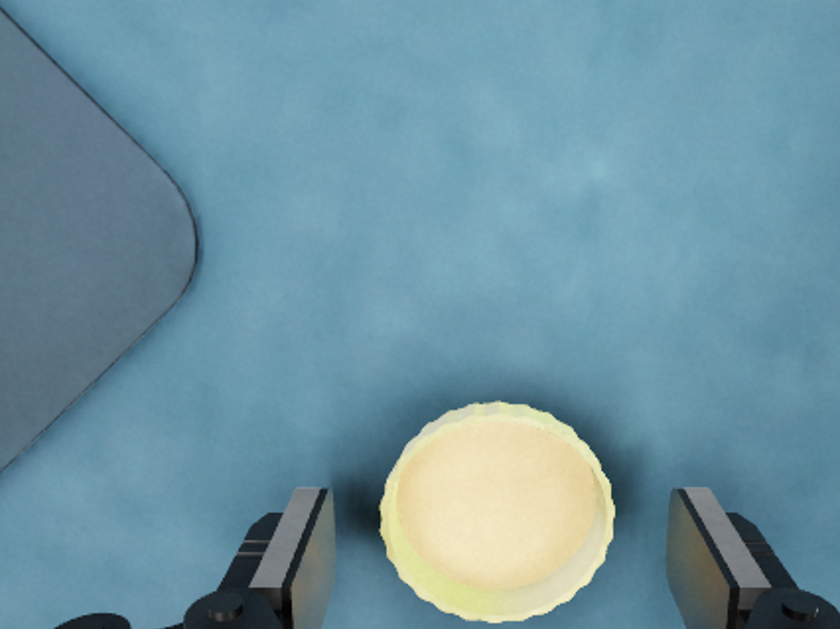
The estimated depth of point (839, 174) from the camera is 15.7 cm.
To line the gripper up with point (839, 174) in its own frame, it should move 6.6 cm right and 7.1 cm up.
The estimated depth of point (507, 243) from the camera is 16.1 cm.
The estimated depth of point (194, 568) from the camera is 18.0 cm.
